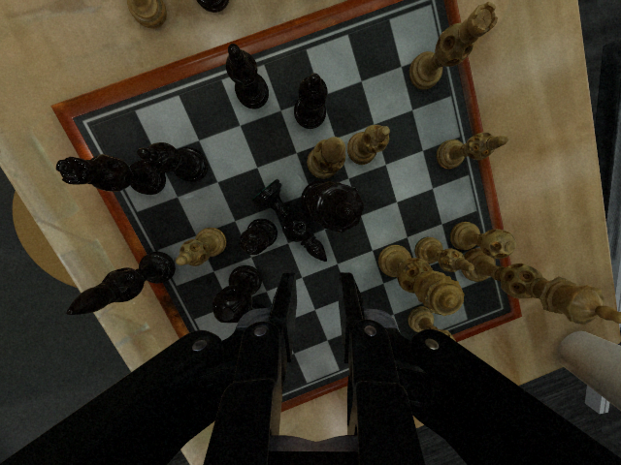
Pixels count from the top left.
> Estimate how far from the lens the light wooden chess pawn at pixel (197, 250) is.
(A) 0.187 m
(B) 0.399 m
(A) 0.187 m
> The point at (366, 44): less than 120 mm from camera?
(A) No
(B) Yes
(A) No
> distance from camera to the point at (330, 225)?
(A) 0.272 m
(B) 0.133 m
(B) 0.133 m
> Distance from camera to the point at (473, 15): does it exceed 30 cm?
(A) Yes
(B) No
(B) No
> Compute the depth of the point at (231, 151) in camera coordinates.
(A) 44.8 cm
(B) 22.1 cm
(B) 22.1 cm
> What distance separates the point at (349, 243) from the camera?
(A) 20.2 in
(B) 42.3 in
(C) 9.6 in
(C) 9.6 in
